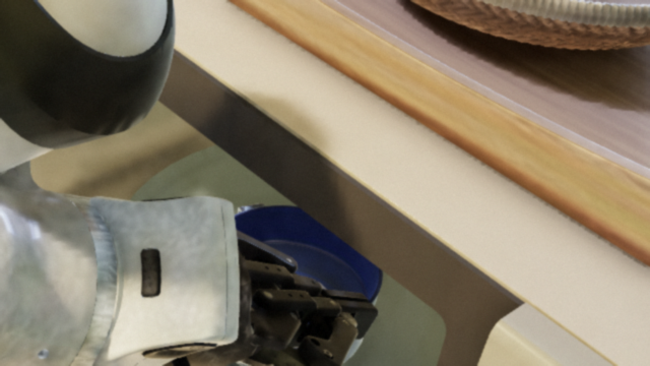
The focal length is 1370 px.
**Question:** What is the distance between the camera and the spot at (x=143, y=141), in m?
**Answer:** 0.981 meters

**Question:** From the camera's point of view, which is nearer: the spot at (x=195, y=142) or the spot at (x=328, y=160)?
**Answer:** the spot at (x=328, y=160)

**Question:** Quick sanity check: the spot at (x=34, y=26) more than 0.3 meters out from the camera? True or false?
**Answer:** true

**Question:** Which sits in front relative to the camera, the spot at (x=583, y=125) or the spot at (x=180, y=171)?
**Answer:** the spot at (x=583, y=125)

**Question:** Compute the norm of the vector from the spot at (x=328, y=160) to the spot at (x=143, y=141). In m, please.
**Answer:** 0.386 meters

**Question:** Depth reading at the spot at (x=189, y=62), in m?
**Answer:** 0.662 meters

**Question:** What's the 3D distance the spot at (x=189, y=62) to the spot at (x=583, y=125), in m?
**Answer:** 0.192 meters

